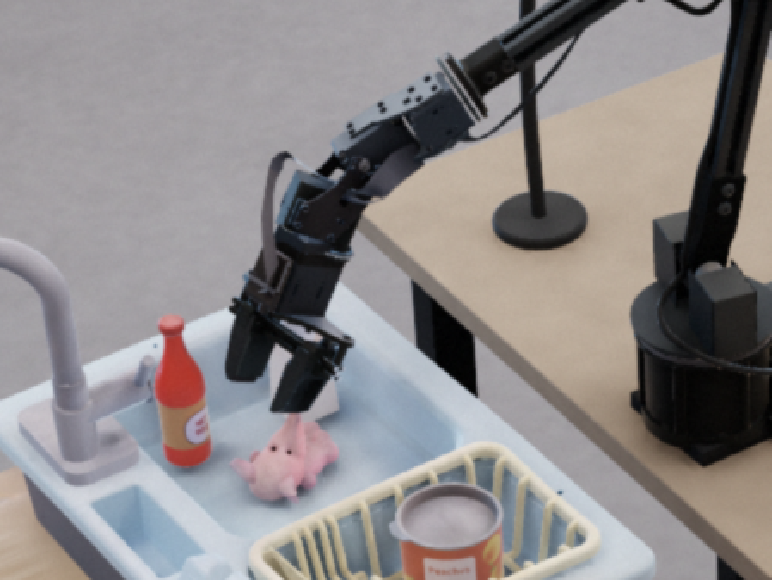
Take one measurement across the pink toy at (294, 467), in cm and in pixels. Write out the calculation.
True span ≈ 4.3 cm
Opposite edges: (270, 439), (312, 488)
Span in pixels = sqrt((312 - 270)^2 + (488 - 439)^2) = 65 px
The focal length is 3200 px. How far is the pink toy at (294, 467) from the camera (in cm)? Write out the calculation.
Distance = focal length * true span / span in pixels = 3200 * 4.3 / 65 = 211.7 cm
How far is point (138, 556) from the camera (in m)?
1.967
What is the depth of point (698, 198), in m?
2.094
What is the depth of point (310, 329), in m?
2.017
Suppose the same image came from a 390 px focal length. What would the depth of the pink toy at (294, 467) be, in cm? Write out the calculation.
Distance = focal length * true span / span in pixels = 390 * 4.3 / 65 = 25.8 cm
